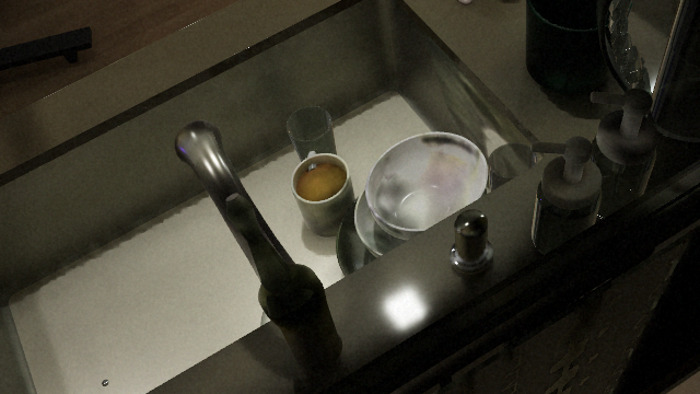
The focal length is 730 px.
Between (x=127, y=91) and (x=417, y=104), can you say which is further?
(x=417, y=104)

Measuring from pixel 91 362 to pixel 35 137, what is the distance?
1.062 ft

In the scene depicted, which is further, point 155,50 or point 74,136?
point 155,50

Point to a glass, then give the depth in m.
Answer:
(303, 135), 1.142 m

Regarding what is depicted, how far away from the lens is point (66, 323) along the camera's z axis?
3.527ft

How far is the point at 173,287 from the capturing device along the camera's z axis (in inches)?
42.60

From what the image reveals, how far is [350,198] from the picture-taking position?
41.16 inches

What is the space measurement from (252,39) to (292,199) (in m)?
0.255

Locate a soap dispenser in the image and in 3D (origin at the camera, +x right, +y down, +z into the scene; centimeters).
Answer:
(561, 197), at (19.8, 0.1, 68.6)

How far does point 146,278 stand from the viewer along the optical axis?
3.599 feet

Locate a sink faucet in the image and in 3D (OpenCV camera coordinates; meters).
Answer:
(245,213), at (-0.086, 0.014, 0.600)

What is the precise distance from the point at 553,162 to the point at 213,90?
532 millimetres

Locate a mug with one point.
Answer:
[319,183]

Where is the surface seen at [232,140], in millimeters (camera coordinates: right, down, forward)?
(-183, -88, 1140)

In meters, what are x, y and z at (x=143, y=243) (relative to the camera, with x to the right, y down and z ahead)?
(-0.319, 0.072, 1.132)

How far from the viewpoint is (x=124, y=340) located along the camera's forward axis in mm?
1046

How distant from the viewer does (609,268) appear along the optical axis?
2.509ft

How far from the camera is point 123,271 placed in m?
1.109

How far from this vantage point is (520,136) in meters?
0.915

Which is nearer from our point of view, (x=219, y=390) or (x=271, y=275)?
(x=271, y=275)

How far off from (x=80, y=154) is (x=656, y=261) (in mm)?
749
